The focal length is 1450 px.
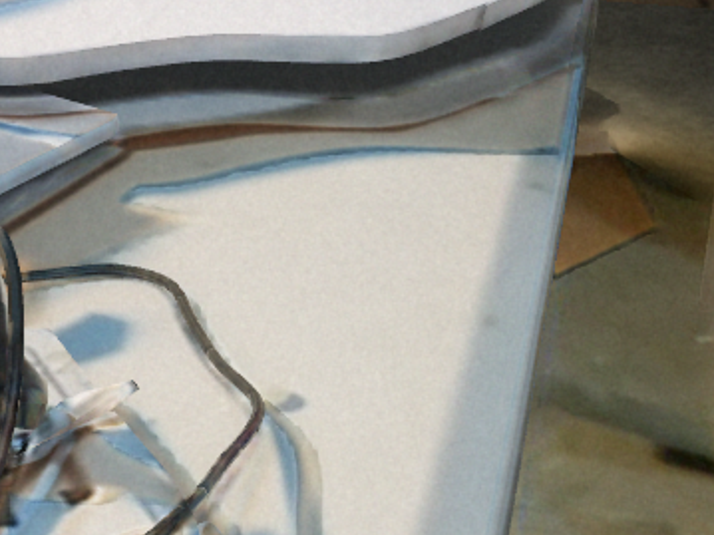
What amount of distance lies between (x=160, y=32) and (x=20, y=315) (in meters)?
0.275

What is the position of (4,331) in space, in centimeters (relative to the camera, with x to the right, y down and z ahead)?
(-8.5, 1.5, 35.3)

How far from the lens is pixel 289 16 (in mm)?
613

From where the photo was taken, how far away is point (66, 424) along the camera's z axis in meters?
0.366

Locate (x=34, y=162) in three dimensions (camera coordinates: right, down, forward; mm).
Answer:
(-118, -39, 534)

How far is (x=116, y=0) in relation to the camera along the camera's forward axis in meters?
0.623

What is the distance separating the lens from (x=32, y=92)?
0.596 m

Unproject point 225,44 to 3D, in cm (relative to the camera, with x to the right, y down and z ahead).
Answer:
(-5.4, -9.1, 59.5)

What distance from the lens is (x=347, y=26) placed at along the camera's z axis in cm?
60.2

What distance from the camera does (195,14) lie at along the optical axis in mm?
612

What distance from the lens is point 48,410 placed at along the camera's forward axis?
378 mm

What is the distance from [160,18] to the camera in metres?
0.606

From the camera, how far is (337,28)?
60.0 cm
